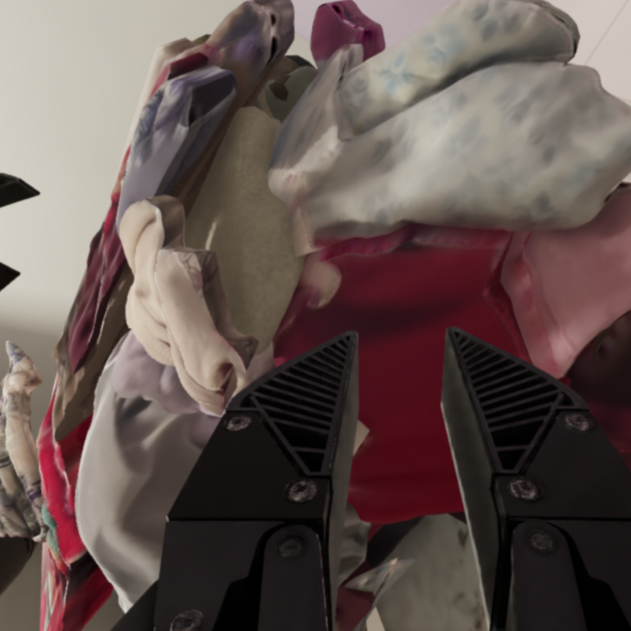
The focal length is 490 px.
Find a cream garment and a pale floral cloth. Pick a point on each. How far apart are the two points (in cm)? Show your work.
Cream garment: at (165, 284), depth ≈ 21.8 cm
Pale floral cloth: at (545, 149), depth ≈ 24.5 cm
Gap in the image plane ≈ 19.2 cm
Depth gap = 24.5 - 21.8 = 2.7 cm
Total distance = sqrt(gap in the image plane^2 + depth gap^2) = sqrt(19.2^2 + 2.7^2) = 19.4 cm
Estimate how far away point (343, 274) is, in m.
0.262
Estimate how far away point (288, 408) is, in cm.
10.4
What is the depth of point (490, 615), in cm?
8.1
